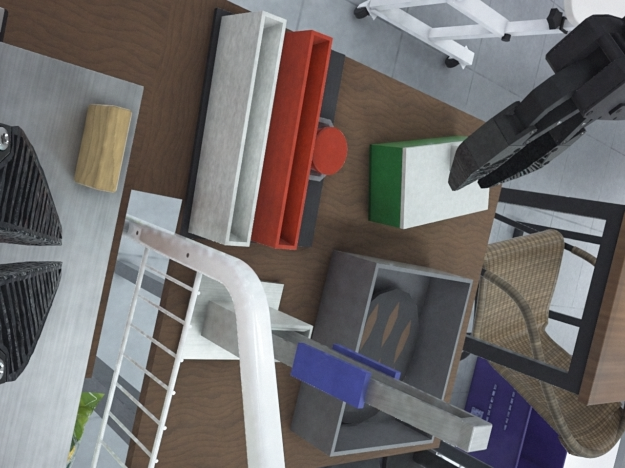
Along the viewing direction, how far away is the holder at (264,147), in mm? 451 mm
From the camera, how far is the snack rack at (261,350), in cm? 34.0 cm
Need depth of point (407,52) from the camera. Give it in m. 1.911 m
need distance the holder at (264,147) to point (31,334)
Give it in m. 0.302 m
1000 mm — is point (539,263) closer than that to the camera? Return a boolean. False
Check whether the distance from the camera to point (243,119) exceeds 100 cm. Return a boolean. False
